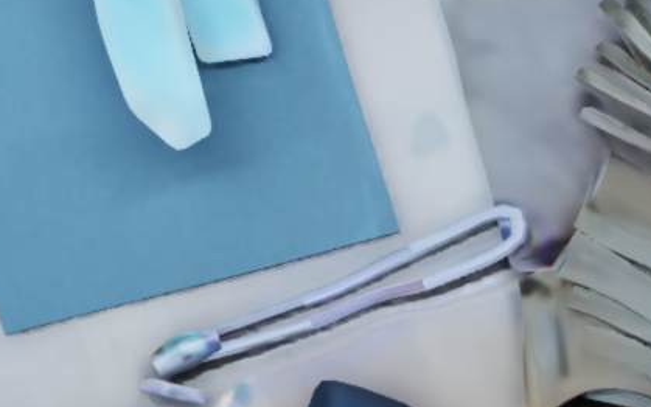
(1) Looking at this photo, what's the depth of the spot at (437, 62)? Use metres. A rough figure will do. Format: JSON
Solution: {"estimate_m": 1.10}
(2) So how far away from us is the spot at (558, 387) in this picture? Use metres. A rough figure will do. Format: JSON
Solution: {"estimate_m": 1.06}
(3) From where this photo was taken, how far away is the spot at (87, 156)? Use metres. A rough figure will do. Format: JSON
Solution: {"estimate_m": 1.09}
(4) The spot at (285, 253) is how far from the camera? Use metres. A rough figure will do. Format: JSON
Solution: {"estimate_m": 1.09}
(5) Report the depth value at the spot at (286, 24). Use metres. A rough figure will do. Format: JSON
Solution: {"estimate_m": 1.10}
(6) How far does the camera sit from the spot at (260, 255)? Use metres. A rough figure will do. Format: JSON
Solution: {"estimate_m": 1.09}
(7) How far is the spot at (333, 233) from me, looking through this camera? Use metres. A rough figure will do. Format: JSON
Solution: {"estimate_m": 1.09}
